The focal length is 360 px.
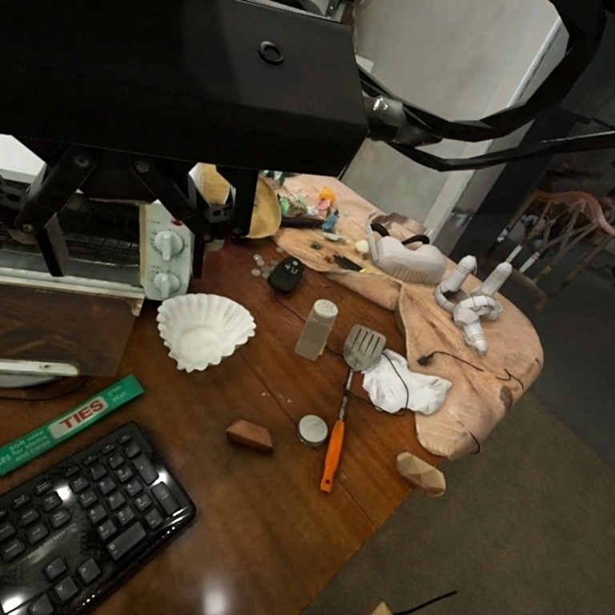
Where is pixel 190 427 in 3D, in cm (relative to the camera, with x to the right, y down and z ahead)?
(-15.5, 15.9, 47.1)

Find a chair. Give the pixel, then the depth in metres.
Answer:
(577, 199), 1.590 metres

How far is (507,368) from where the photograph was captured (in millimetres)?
747

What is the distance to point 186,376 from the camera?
1.727ft

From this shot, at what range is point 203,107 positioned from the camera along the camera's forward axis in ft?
0.260

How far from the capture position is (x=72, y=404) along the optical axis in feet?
1.476

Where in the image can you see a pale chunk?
(416, 473)

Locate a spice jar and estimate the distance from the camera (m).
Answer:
(327,311), 0.563 m

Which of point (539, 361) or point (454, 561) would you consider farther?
point (454, 561)

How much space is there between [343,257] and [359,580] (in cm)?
96.8

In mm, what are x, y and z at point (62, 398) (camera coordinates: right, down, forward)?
(-312, 116, 452)

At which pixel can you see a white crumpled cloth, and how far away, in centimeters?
[429, 391], 60.8 centimeters

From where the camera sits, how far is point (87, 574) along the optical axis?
32.4cm

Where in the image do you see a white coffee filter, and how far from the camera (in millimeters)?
[221, 320], 609 millimeters

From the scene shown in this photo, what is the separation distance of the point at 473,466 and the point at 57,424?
155.7cm

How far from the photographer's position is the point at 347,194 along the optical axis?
4.071ft

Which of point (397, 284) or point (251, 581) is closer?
point (251, 581)

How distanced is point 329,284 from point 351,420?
1.125ft

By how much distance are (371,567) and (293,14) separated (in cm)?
136.3

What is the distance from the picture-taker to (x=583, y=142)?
10.1cm

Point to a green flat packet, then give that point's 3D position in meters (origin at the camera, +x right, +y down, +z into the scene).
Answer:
(82,412), at (-0.278, 0.130, 0.439)

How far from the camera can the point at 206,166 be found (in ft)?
2.546

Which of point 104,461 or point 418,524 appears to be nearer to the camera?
point 104,461
